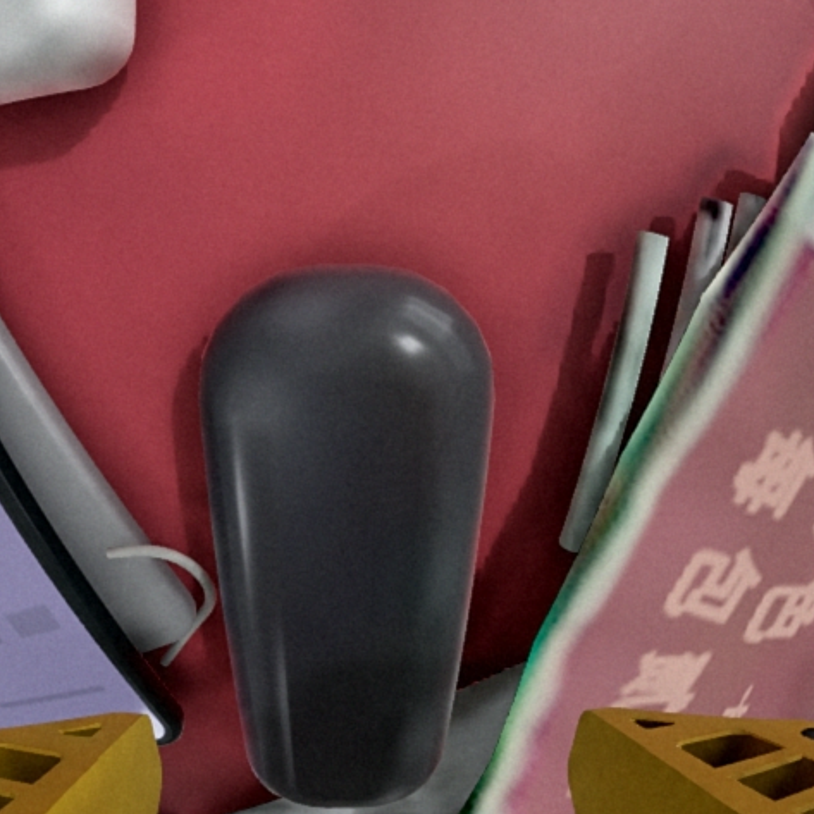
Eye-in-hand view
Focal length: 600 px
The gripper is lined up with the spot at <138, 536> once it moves 49 mm to the left and 16 mm up.
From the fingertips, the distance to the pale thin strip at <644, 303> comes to 91 mm.
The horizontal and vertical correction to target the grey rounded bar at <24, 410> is 69 mm to the left and 47 mm up.
